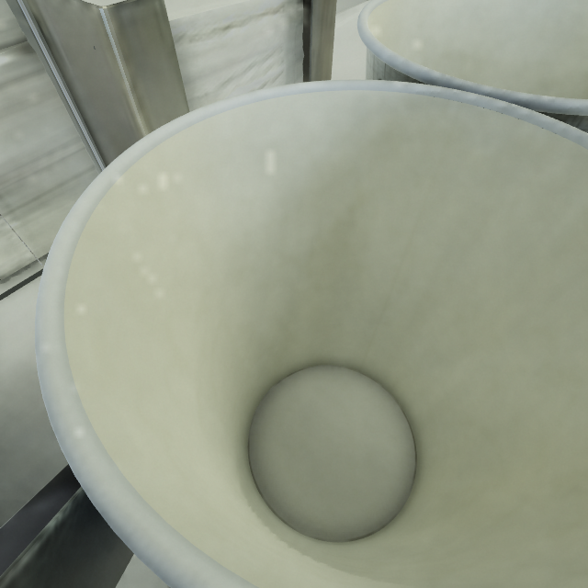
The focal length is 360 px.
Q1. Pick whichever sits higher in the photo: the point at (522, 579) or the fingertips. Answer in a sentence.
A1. In the photo, the fingertips appear higher than the point at (522, 579).

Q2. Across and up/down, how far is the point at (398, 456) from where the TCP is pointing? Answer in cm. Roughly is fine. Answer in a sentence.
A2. Shift it 2cm right and 3cm down.

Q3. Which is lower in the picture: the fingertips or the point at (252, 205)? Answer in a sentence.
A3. In the picture, the fingertips appear lower than the point at (252, 205).

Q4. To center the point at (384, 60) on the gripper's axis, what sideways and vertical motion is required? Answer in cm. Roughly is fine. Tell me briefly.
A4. Approximately 1cm right and 9cm up.

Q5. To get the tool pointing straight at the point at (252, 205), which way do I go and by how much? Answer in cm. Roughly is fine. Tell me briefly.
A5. 2cm left and 5cm up, then it's aligned.

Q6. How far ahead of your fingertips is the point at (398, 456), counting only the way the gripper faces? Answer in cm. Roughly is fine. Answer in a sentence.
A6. That'd be 4cm.

